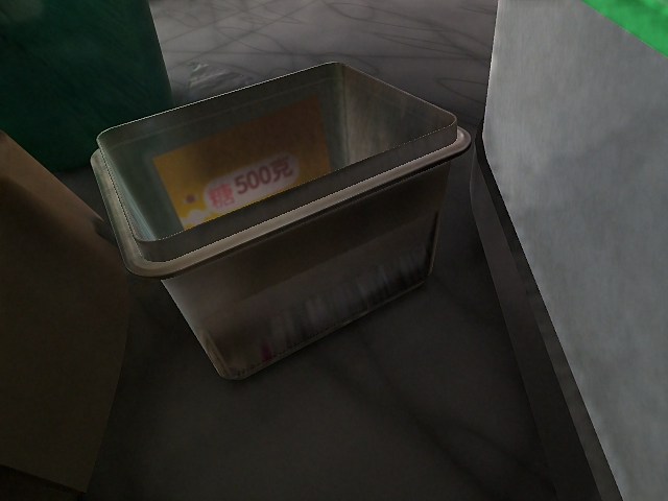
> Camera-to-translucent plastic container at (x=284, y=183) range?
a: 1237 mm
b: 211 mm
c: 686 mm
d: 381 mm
d: 381 mm
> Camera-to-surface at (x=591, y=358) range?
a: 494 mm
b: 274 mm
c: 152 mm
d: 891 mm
c: 152 mm
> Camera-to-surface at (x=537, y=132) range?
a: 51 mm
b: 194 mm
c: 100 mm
b: 194 mm
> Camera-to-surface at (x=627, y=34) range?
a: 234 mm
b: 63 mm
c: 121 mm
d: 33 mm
c: 121 mm
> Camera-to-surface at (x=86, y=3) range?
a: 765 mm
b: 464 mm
b: 464 mm
